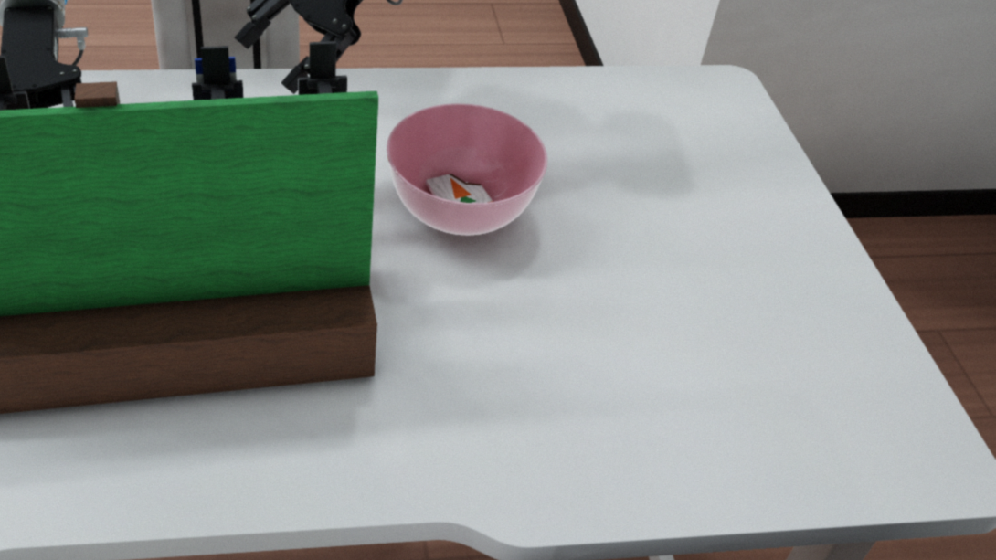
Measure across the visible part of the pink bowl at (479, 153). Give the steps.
Physical size ~ 14.7 cm
Opposite edges: (390, 169), (546, 169)
Size in the image = 546 - 390 = 156 px
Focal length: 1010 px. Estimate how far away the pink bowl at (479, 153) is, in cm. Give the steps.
Distance = focal length * physical size / size in the image = 1010 * 14.7 / 156 = 95.2 cm
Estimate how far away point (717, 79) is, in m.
1.184
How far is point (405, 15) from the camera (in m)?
2.655
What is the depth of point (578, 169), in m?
1.044
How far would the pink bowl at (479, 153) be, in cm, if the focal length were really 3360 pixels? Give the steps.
Distance = focal length * physical size / size in the image = 3360 * 14.7 / 156 = 316.6 cm
